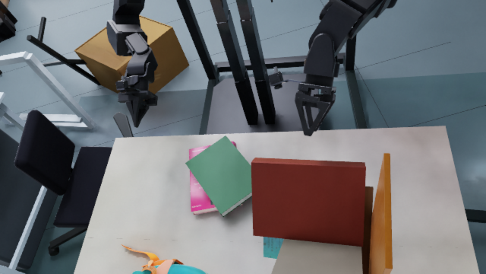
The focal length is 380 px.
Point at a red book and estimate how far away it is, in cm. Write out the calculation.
Pixel: (295, 160)
Edge pixels: (252, 159), (365, 164)
Size in the image = sqrt((365 - 252)^2 + (164 - 159)^2) = 113 px
Real size ≈ 23.3 cm
Distance = focal length * real size / size in the image = 380 * 23.3 / 113 = 78.4 cm
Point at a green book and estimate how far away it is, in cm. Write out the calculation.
Pixel: (228, 179)
Edge pixels: (204, 190), (246, 160)
Size in the image = sqrt((246 - 204)^2 + (190 - 160)^2) = 52 px
Real size ≈ 16.8 cm
Distance = focal length * real size / size in the image = 380 * 16.8 / 52 = 122.8 cm
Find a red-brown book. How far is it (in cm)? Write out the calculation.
Pixel: (280, 186)
Edge pixels: (252, 201), (364, 206)
Size in the image = sqrt((364 - 252)^2 + (206 - 201)^2) = 112 px
Real size ≈ 23.1 cm
Distance = focal length * real size / size in the image = 380 * 23.1 / 112 = 78.4 cm
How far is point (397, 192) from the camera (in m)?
1.140
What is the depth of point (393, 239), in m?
1.070
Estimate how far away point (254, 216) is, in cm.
82.2
